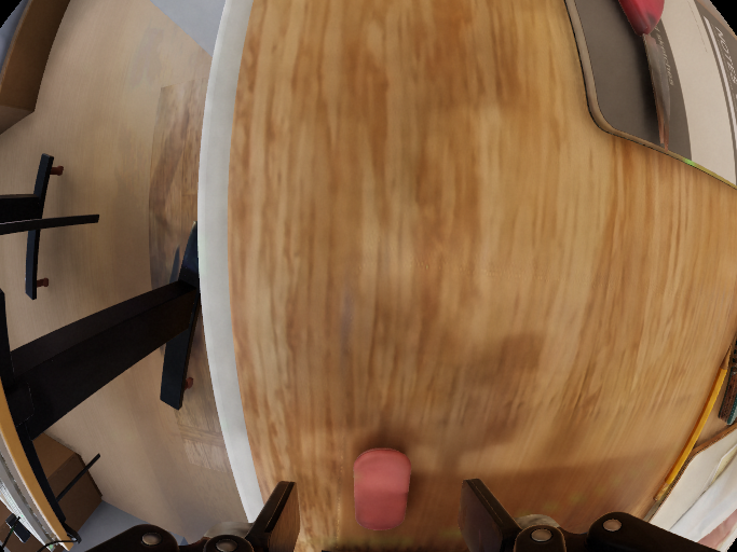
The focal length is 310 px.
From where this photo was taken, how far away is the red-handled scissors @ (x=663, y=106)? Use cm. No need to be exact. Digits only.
7
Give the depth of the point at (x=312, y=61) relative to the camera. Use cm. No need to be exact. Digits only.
8
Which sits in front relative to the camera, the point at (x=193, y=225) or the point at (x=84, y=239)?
point at (x=193, y=225)
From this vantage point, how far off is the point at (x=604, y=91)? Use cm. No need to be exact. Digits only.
7
